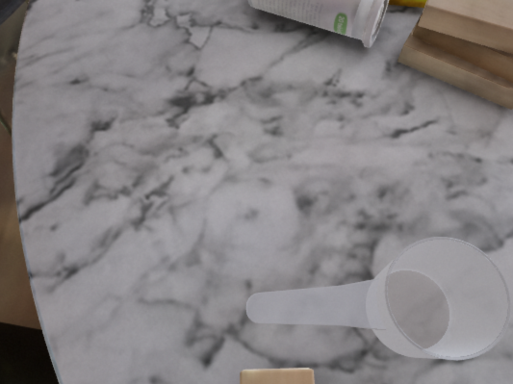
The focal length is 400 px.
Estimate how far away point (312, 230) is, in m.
0.21
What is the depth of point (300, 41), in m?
0.27
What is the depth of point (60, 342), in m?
0.19
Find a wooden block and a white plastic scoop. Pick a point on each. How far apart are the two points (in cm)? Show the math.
Wooden block: at (437, 67), depth ~ 24.3 cm
White plastic scoop: at (480, 307), depth ~ 17.3 cm
Gap in the image plane ~ 12.6 cm
Depth gap = 24.3 - 17.3 = 7.0 cm
Distance = sqrt(gap in the image plane**2 + depth gap**2) = sqrt(12.6**2 + 7.0**2) = 14.4 cm
